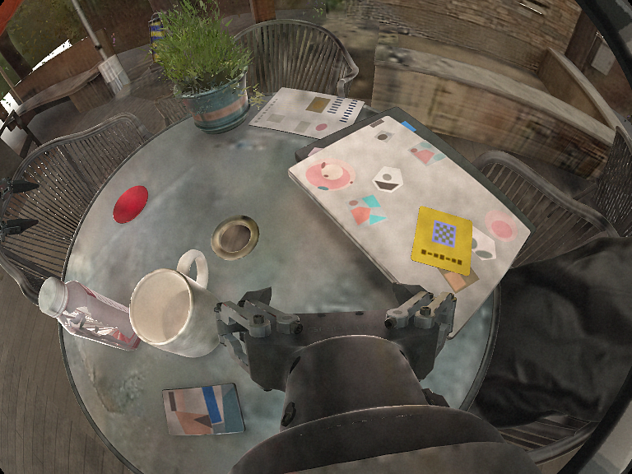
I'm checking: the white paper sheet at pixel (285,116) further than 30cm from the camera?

yes

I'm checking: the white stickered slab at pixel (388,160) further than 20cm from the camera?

yes

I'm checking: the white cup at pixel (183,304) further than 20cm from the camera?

yes

